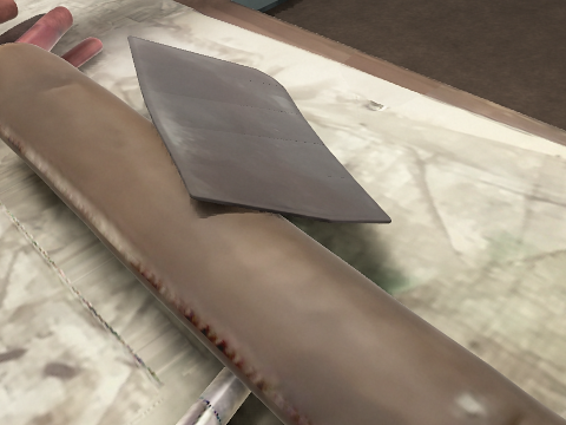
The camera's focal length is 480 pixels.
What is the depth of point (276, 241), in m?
0.10
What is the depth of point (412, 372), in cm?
8.0
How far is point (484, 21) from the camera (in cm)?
131.2
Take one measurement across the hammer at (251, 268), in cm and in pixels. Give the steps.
Physical size ≈ 3.2 cm
Endpoints: (200, 340), (286, 219)
Size in pixels = √((286 - 200)² + (340 - 219)²) = 148 px
